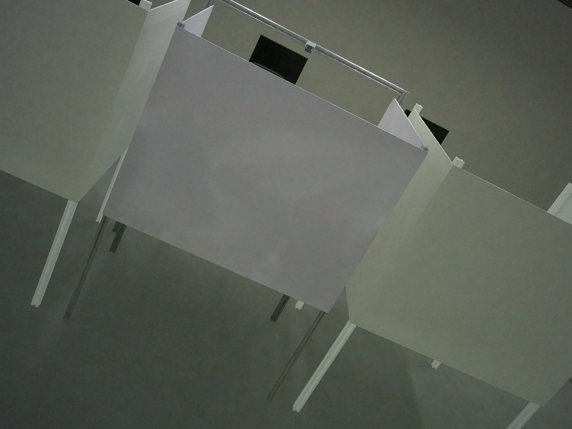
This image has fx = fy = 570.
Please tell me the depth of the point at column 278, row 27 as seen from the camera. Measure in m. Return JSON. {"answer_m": 3.41}
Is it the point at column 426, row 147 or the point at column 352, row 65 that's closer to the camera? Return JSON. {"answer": "point at column 426, row 147"}
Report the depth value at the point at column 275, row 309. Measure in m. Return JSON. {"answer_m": 3.97}
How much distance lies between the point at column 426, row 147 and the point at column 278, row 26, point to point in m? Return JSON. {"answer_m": 1.31}
